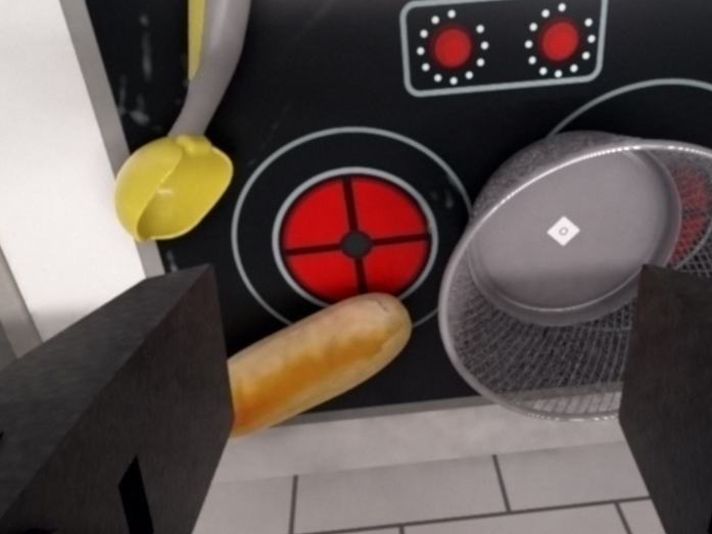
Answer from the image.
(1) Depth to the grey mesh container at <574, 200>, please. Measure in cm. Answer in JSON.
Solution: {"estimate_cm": 25.8}
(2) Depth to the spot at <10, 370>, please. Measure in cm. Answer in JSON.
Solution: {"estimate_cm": 6.0}
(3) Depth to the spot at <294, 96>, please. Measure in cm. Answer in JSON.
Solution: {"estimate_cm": 23.8}
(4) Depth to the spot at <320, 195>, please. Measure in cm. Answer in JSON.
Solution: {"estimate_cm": 25.8}
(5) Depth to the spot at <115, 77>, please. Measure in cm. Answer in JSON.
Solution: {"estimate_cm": 23.5}
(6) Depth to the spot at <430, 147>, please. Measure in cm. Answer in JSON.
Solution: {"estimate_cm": 24.8}
